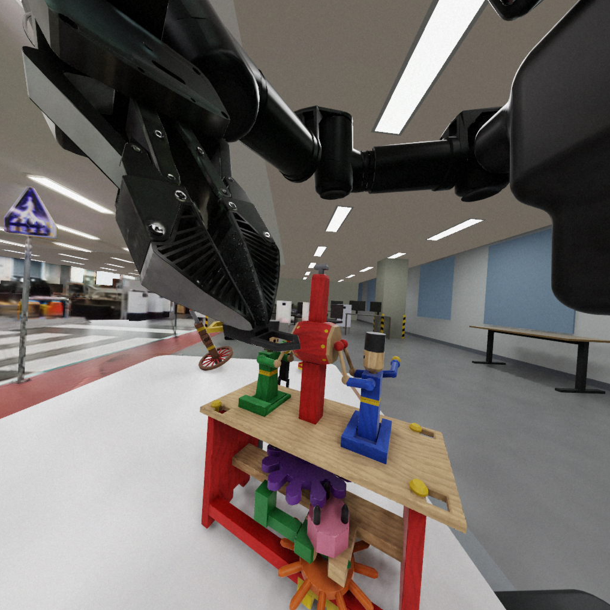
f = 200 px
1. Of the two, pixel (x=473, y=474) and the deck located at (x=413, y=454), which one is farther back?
pixel (x=473, y=474)
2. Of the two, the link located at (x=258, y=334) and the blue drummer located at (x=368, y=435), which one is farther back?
the blue drummer
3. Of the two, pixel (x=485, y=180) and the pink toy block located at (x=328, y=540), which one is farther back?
pixel (x=485, y=180)
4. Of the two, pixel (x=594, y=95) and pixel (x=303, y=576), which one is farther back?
pixel (x=594, y=95)
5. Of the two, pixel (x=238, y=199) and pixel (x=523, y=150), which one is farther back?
pixel (x=523, y=150)
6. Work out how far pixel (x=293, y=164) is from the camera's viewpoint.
0.329 m
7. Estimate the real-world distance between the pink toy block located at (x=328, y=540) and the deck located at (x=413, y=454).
0.074 m
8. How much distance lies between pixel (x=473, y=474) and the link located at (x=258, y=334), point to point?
1.871 m
